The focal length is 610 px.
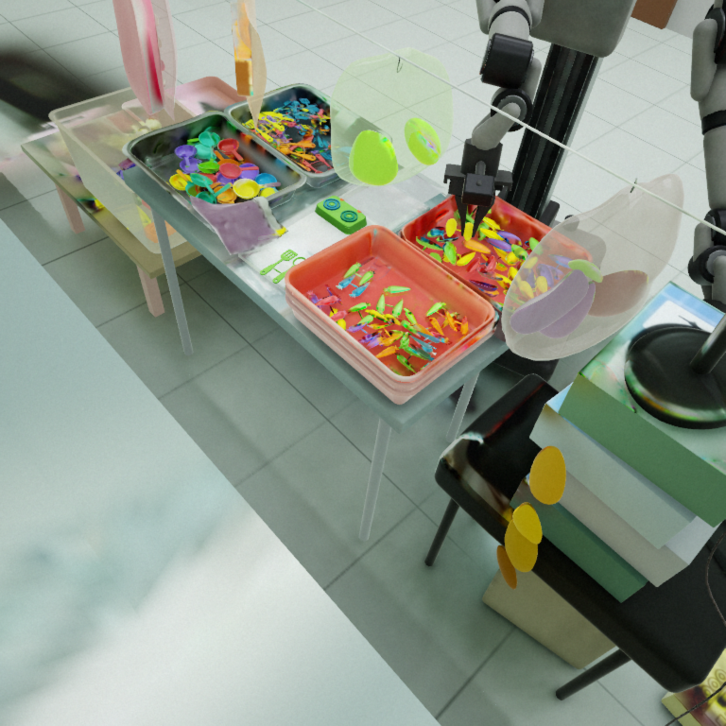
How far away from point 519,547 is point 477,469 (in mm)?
134

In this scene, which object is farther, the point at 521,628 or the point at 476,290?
the point at 521,628

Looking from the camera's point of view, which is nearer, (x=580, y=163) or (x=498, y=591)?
(x=498, y=591)

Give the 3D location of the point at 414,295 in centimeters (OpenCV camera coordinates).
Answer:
(8.0, -10.5, 94.7)

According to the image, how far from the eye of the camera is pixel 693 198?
7.068 ft

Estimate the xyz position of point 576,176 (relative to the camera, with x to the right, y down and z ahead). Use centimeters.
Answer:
(76.6, -67.1, 218.7)

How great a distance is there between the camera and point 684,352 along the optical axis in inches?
24.89

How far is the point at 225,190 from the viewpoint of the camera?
1076mm

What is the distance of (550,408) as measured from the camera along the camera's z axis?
2.305ft

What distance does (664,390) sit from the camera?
601mm

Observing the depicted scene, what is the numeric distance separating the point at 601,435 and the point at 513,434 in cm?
29.9

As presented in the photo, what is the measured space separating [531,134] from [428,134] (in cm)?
81.9

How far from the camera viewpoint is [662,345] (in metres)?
0.641

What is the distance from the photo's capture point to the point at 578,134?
7.779 feet

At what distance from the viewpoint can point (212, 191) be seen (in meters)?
1.070

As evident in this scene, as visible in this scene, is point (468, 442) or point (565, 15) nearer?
point (468, 442)

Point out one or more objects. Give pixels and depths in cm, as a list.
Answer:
- translucent green bag (387, 99): 61.8 cm
- yellow oval toy (526, 540): 81.1 cm
- purple cloth (235, 226): 100.3 cm

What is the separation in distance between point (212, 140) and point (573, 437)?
35.66 inches
